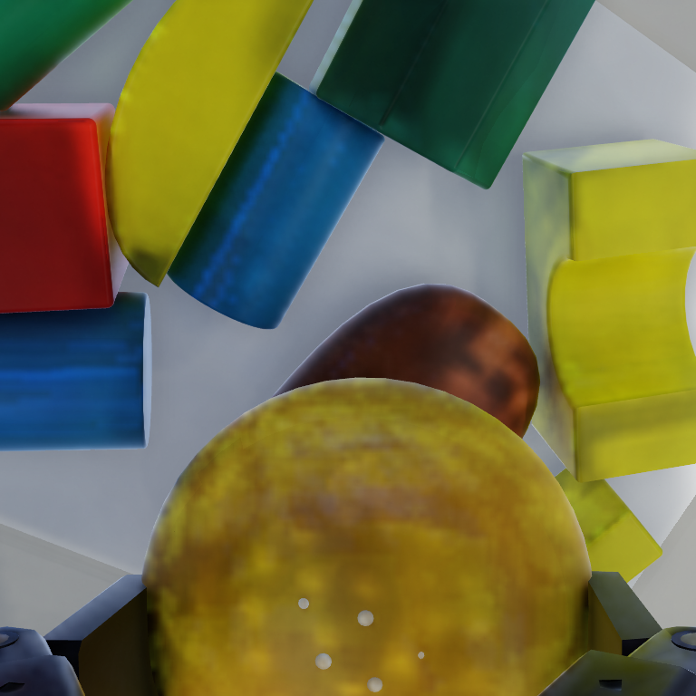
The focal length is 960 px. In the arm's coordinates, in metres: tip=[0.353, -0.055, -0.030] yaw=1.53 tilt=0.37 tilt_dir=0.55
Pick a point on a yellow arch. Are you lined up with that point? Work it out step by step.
Yellow arch: at (615, 293)
Where the gripper would land: (349, 527)
Offset right in the picture ≈ 0.055 m
Offset up in the picture ≈ 0.043 m
Picture right, in the arm's axes = (cos(yaw), sin(yaw)) = (cos(1.53), sin(1.53)) = (0.041, 0.999)
Picture up, in the arm's axes = (-sin(yaw), cos(yaw)) = (-0.999, 0.041)
Move = offset right × picture right + offset up × picture up = 0.055 × (0.041, 0.999) + 0.043 × (-0.999, 0.041) = (-0.041, 0.057) m
Target = tip + move = (0.353, -0.055) + (-0.041, 0.057) = (0.312, 0.002) m
Distance to move = √((-0.041)² + 0.057²) = 0.070 m
Lined up (within 0.02 m)? 0.070 ≥ 0.02, so no
